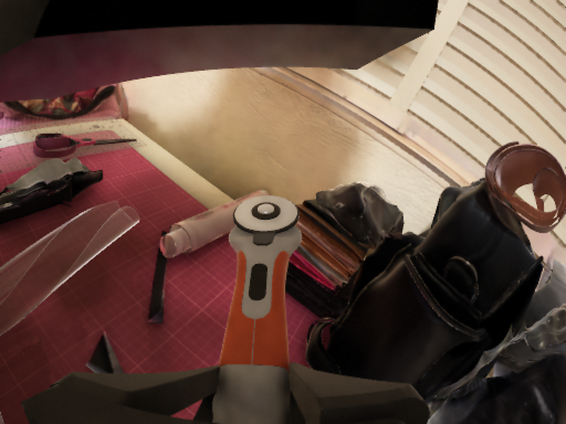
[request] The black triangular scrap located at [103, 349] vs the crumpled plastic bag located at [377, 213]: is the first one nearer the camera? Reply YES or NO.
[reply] YES
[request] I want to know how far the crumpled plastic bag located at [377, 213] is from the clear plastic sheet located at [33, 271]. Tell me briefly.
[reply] Around 37.7 cm, point to point.
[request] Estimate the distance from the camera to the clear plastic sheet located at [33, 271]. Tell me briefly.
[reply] That's 20.1 cm.
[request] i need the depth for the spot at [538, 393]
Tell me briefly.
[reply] It's 13.9 cm away.
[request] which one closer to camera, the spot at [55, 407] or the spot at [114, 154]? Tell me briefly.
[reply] the spot at [55, 407]
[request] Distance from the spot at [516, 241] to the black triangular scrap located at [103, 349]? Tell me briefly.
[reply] It comes to 35.1 cm.
